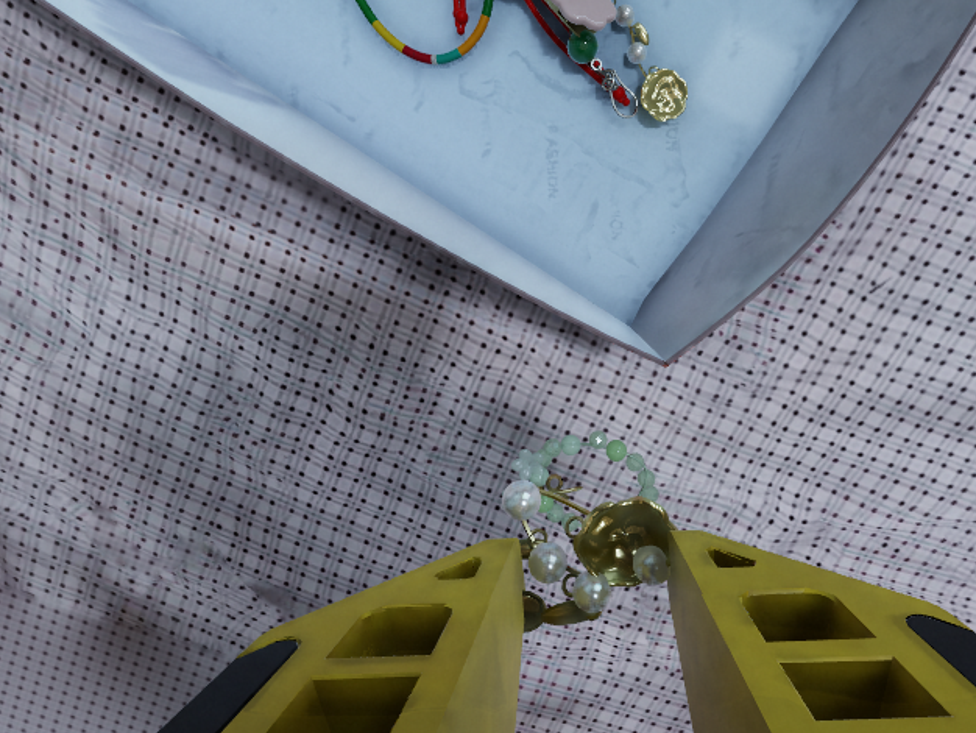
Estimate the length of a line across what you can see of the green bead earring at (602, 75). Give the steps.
Physical span ≈ 3.1 cm
Endpoints: (575, 34), (631, 118)
Span in the image = √((631 - 575)² + (118 - 34)²) = 101 px
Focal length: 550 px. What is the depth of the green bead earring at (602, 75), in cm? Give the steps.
Distance from the camera = focal length · physical span / span in the image = 550 · 3.1 / 101 = 16.9 cm
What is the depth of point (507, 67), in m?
0.18
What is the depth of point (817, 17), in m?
0.18
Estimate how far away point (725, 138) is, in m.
0.19
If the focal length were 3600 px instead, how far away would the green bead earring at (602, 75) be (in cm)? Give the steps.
Distance from the camera = focal length · physical span / span in the image = 3600 · 3.1 / 101 = 110.5 cm
